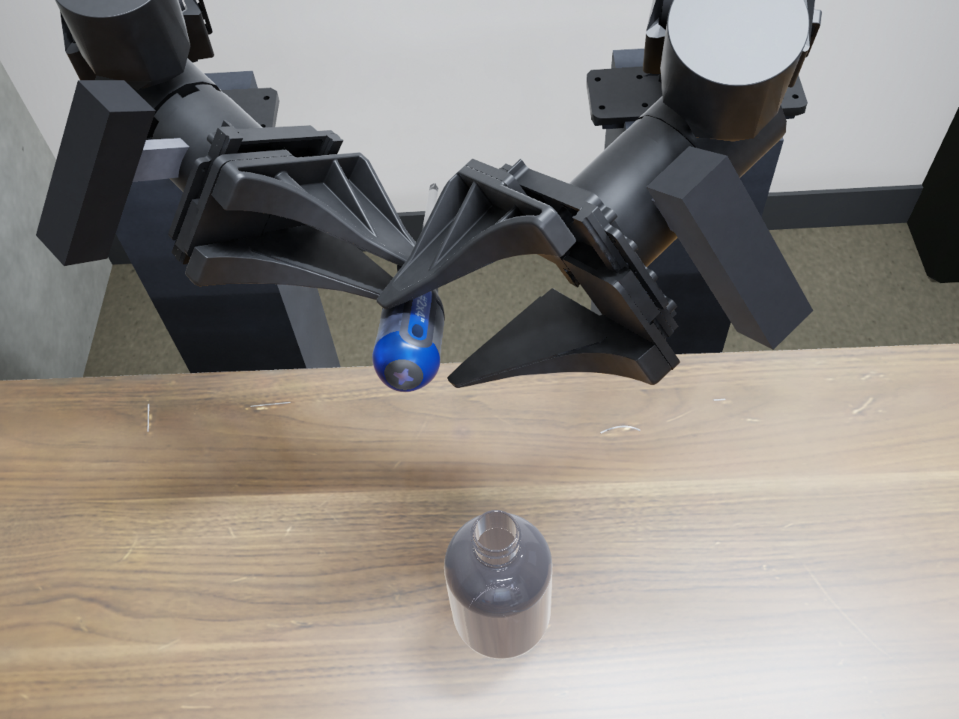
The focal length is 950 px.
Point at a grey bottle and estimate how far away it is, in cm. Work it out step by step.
Position in the image: (486, 591)
Opposite edges: (446, 584), (552, 584)
Size in pixels = 552 - 446 = 106 px
True size ≈ 6.0 cm
Depth = focal length * true size / size in pixels = 950 * 6.0 / 106 = 53.8 cm
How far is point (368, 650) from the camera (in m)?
0.618
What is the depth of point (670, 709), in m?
0.589
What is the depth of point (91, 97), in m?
0.433
